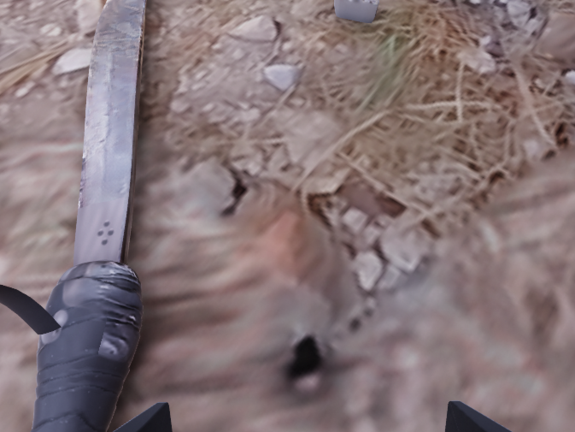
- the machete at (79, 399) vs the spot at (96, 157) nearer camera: The machete at (79, 399).
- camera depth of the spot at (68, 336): 0.173m.
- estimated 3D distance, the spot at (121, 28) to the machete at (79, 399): 0.254m.
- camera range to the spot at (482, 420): 0.089m.
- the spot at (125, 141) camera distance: 0.249m.
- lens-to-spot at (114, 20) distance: 0.312m.
